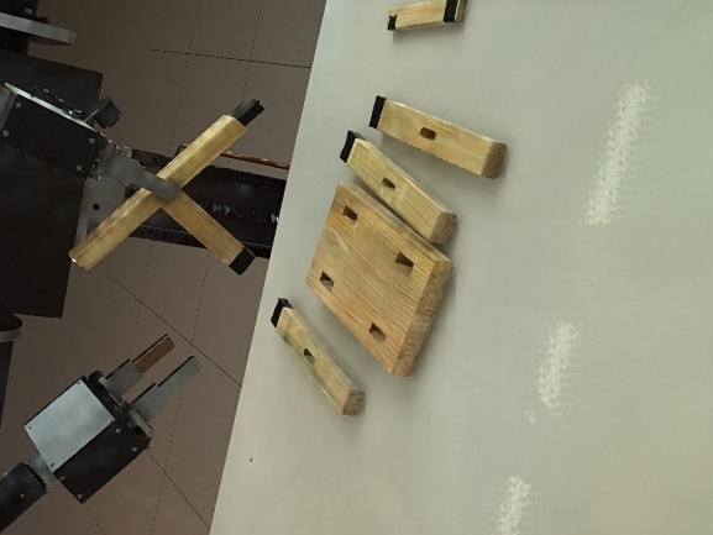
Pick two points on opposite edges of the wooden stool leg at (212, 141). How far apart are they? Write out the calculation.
True span ≈ 11.9 cm
Endpoints: (168, 181), (259, 101)
Span in the image = √((259 − 168)² + (181 − 101)²) = 121 px
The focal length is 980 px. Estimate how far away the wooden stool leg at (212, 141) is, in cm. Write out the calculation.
Depth = focal length × true span / span in the image = 980 × 11.9 / 121 = 96.4 cm
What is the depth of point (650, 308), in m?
0.77
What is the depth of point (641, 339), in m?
0.78
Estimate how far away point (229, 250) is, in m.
1.02
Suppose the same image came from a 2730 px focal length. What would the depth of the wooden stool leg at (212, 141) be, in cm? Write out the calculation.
Depth = focal length × true span / span in the image = 2730 × 11.9 / 121 = 268.5 cm
